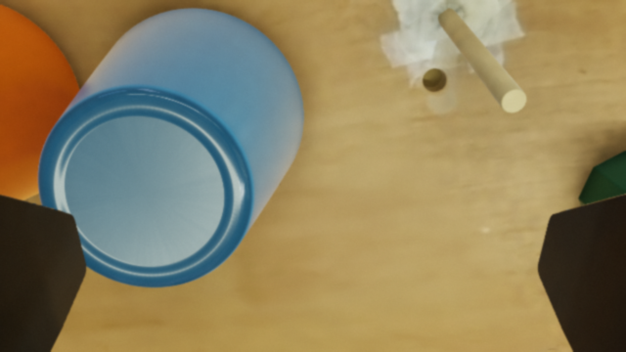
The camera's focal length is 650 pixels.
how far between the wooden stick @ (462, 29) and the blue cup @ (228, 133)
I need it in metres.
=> ~0.091 m
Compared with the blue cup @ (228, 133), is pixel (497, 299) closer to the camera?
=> Nope
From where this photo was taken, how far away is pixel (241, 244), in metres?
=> ~0.259 m
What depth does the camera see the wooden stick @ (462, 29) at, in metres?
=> ~0.207 m
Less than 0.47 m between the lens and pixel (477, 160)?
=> Yep
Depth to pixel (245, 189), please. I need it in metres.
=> ~0.162 m
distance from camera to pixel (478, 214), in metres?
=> ~0.255 m
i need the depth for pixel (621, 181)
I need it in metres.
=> ~0.229 m
